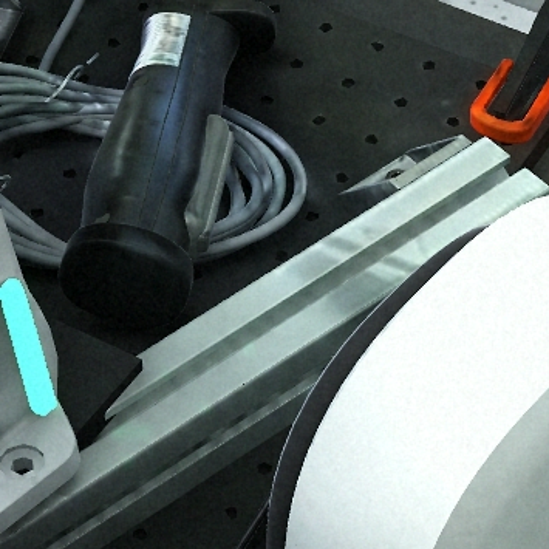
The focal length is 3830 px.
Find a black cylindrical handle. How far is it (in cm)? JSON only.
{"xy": [189, 50], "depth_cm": 158.3}
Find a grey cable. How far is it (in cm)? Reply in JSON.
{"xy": [257, 158], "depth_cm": 156.9}
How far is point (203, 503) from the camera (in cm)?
146.1
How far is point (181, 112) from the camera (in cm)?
155.2
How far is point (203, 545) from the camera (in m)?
1.447
